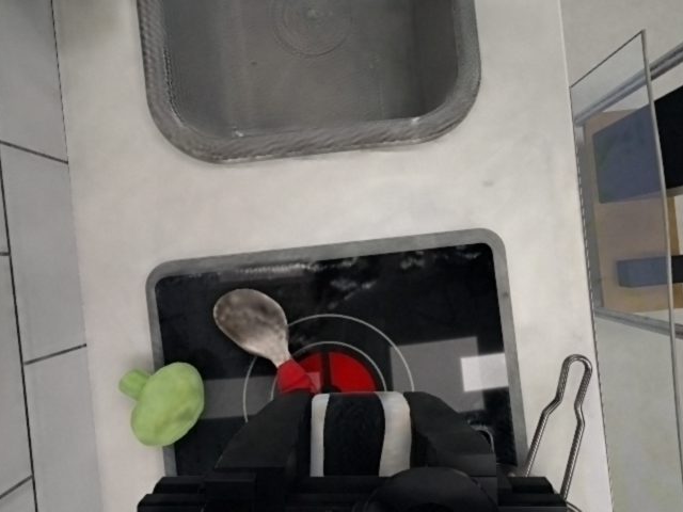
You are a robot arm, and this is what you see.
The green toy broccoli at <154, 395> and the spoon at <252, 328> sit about 51 mm from each other.
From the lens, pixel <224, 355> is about 191 mm away.
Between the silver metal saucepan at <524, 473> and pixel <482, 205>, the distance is 131 mm.
